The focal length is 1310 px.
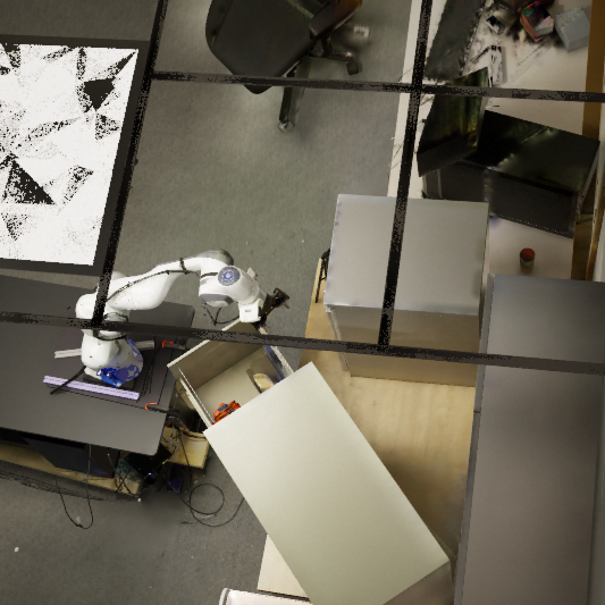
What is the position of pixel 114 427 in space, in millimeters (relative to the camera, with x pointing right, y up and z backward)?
(-701, -465, -4865)

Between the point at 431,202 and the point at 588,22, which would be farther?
the point at 588,22

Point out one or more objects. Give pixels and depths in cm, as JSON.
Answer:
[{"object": "keyboard", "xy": [462, 15], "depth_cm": 534.8}, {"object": "office chair", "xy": [261, 22], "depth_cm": 577.0}, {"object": "beige filing cabinet", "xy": [324, 539], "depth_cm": 365.4}]

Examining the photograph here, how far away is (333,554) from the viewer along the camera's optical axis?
363.5 centimetres

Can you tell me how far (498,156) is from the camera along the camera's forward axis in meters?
4.669

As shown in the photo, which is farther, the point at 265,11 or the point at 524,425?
the point at 265,11

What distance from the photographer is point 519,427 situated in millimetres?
3249

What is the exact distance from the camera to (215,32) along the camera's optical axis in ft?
18.988

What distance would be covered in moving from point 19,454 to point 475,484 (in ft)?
9.301

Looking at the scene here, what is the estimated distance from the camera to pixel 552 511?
3161 millimetres

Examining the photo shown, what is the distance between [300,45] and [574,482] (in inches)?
119.50

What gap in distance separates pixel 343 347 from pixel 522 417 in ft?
2.535

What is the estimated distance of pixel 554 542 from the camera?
3.133m

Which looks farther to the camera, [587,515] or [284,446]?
[284,446]

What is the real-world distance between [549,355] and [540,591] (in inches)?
23.30

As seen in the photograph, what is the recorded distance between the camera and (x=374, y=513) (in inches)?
144.25

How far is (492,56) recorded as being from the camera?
524.4cm

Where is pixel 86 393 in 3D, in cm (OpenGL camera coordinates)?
(-81.1, -34.1, -491.7)
